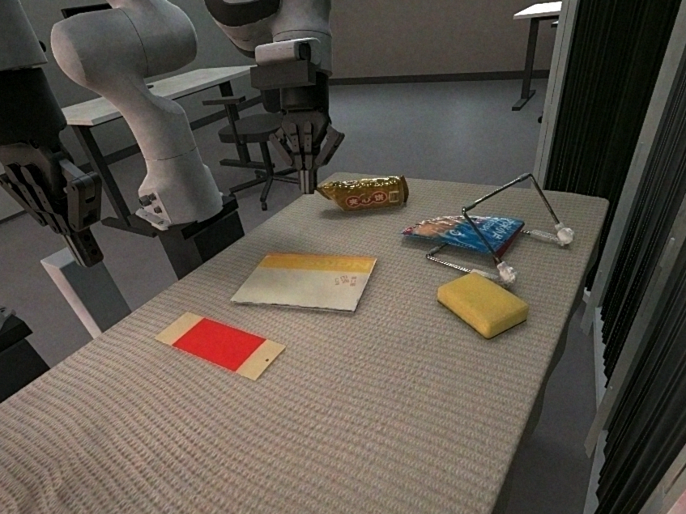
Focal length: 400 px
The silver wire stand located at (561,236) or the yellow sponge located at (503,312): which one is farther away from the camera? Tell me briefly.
That's the silver wire stand.
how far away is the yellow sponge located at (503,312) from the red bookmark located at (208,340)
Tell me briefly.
Looks like 41.5cm.
